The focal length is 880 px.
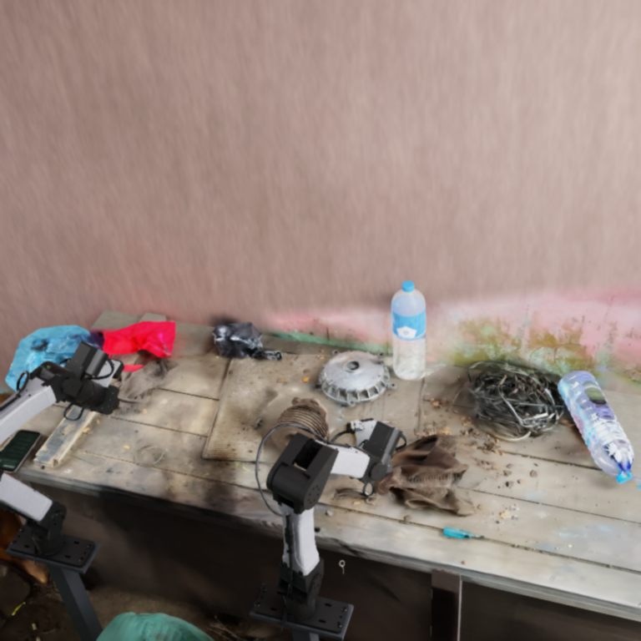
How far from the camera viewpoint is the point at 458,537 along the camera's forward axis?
200.3 cm

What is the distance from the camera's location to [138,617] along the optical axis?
2119 millimetres

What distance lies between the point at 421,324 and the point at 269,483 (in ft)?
2.518

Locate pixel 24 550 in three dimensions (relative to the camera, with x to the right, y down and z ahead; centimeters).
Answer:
(-69.2, 53.8, 206.8)

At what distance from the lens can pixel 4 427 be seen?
179.7 centimetres

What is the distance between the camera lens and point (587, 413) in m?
2.165

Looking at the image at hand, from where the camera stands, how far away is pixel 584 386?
2.217m

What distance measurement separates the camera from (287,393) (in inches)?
94.89

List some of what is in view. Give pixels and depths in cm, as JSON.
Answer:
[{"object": "brown rag", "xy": [410, 482], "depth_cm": 212.2}, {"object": "wooden board", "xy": [51, 450], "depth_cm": 229.4}, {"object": "clear water bottle", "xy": [413, 333], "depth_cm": 229.2}, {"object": "black plastic bag", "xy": [234, 346], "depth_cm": 250.6}, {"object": "grey metal finned cover", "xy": [332, 371], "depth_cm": 239.9}, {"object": "black cable coil", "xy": [519, 407], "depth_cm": 228.7}]

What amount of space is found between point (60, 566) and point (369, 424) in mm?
785

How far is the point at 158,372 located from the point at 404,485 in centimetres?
81.0

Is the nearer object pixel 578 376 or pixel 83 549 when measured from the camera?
pixel 83 549

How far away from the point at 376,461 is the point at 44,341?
1.182m

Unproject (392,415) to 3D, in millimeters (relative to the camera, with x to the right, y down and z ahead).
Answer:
(189, 248, 2318)

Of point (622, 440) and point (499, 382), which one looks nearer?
point (622, 440)

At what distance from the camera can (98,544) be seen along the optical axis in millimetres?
2077

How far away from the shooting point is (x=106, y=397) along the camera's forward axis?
2043 mm

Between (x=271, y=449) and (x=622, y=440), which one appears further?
(x=271, y=449)
